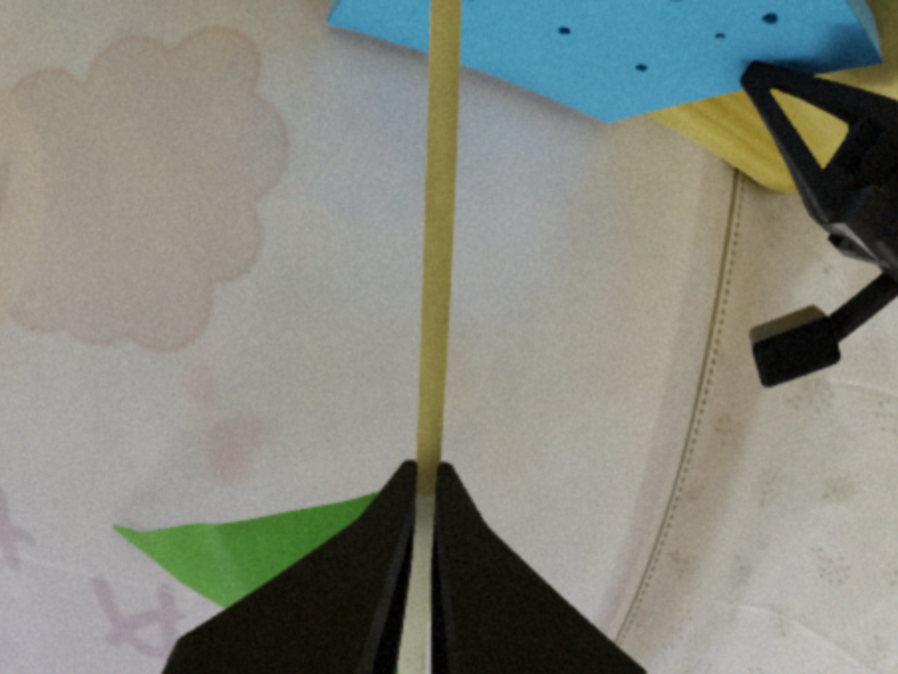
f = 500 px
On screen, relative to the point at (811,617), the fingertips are higher.
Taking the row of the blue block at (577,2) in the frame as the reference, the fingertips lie below it.
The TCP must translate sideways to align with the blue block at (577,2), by 5.9 centimetres right.
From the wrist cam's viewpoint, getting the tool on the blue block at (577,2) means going up.
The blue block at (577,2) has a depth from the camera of 17.9 centimetres.
